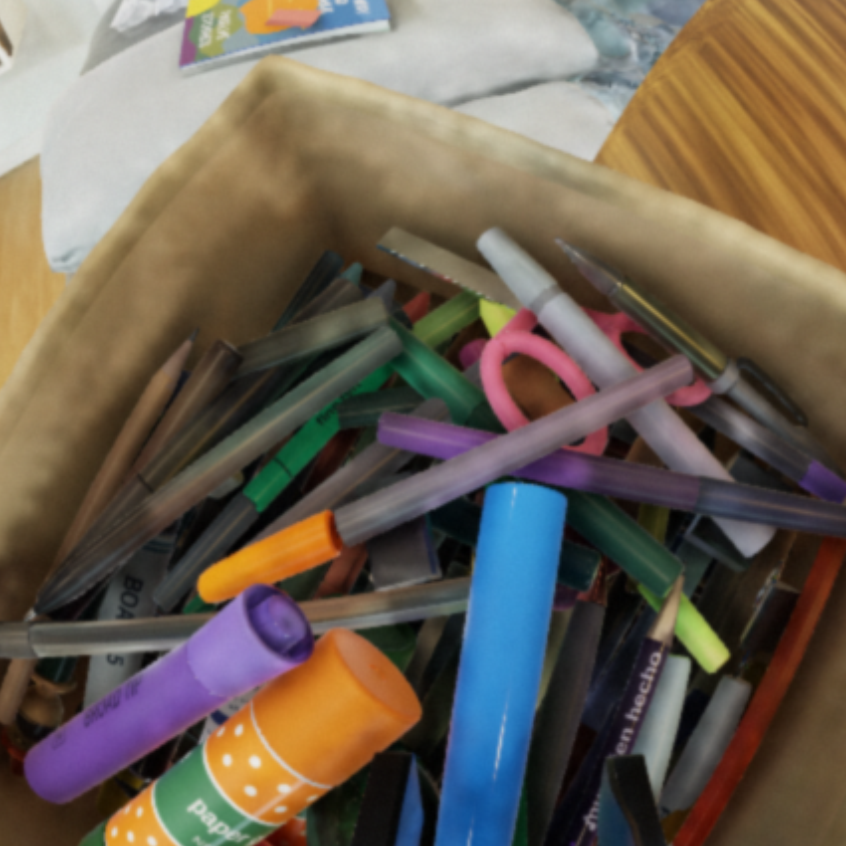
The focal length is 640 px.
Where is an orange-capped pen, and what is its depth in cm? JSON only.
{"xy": [516, 444], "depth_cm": 13.6}
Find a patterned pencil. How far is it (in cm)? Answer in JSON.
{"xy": [622, 737], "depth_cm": 13.1}
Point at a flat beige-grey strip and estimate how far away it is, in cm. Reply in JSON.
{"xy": [421, 253], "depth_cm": 18.9}
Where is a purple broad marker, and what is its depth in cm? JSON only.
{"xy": [142, 715], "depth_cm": 11.1}
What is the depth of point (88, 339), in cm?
13.3
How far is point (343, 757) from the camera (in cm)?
10.8
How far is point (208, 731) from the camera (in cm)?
14.0
